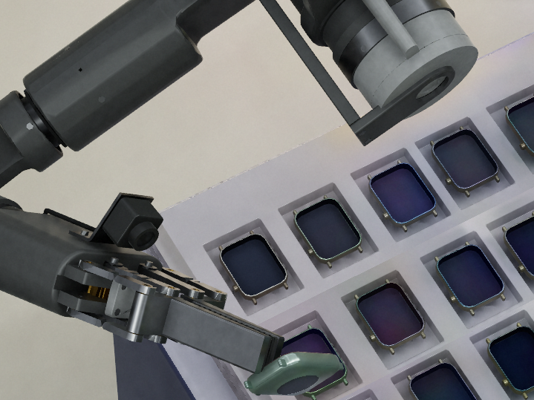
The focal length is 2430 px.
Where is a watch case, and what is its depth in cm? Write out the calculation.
Position in the image: (299, 365)
Edge pixels: (259, 395), (327, 353)
Size in the image = sqrt((327 - 259)^2 + (395 - 353)^2) = 80 px
True size ≈ 4.3 cm
Depth = focal length * true size / size in the image = 2430 * 4.3 / 80 = 130.6 cm
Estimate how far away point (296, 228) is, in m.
1.783
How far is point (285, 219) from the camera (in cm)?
179.6
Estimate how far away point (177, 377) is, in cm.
178.7
